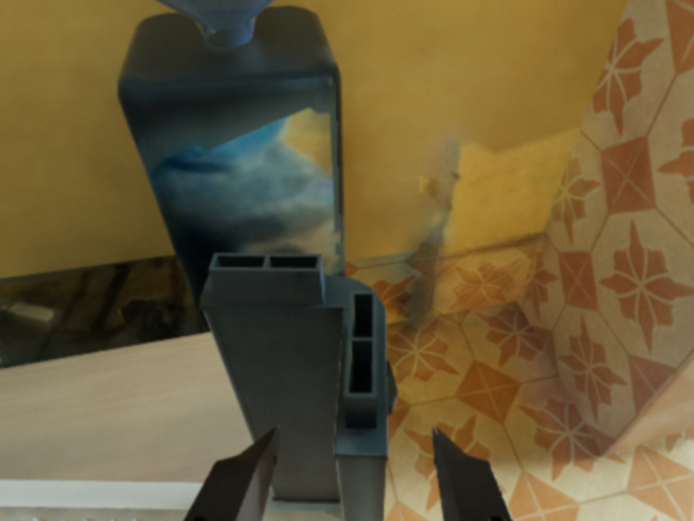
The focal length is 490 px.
the black slotted holder at 312,388 range from camera - 22.1 cm
point 520,439 depth from viewpoint - 119.2 cm
point 613,277 camera depth - 101.6 cm
